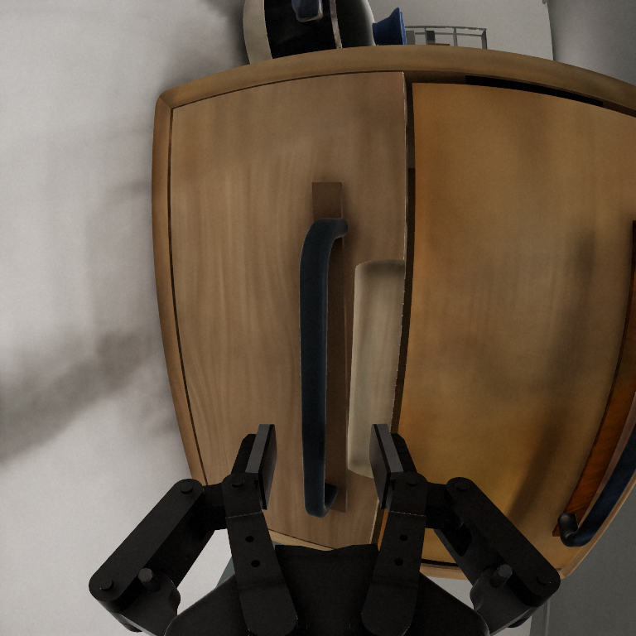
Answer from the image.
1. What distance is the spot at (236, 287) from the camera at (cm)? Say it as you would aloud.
Seventeen centimetres.
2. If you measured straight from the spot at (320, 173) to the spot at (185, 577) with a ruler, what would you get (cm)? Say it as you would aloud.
Thirty-five centimetres.
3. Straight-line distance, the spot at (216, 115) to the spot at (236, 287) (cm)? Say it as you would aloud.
Ten centimetres.
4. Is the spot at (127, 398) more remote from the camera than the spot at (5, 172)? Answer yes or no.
Yes.
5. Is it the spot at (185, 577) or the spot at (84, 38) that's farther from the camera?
The spot at (185, 577).
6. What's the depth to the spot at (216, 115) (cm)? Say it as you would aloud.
Fifteen centimetres.
